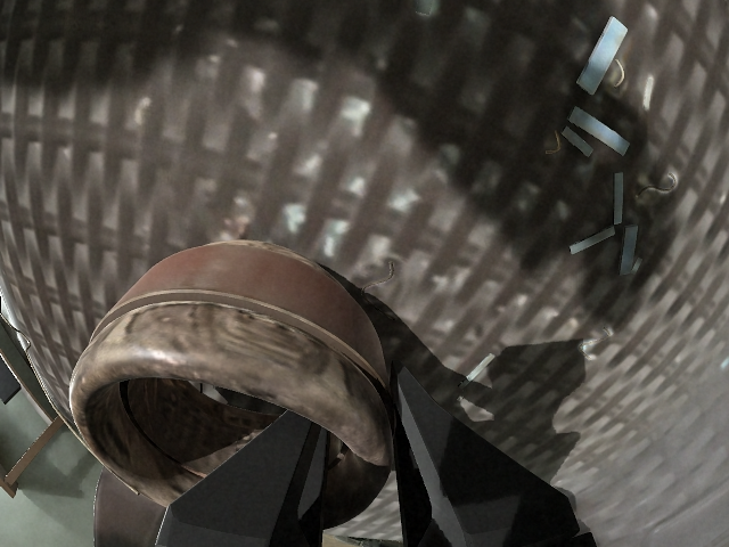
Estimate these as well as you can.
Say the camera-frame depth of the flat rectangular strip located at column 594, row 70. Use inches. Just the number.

2.8

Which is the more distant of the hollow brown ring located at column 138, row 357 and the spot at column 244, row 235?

spot at column 244, row 235

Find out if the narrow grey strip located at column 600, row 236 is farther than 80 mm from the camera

yes

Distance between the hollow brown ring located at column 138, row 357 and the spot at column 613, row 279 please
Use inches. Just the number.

6.7

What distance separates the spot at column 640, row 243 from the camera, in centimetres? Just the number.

10.6

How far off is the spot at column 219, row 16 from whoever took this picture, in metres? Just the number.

0.070

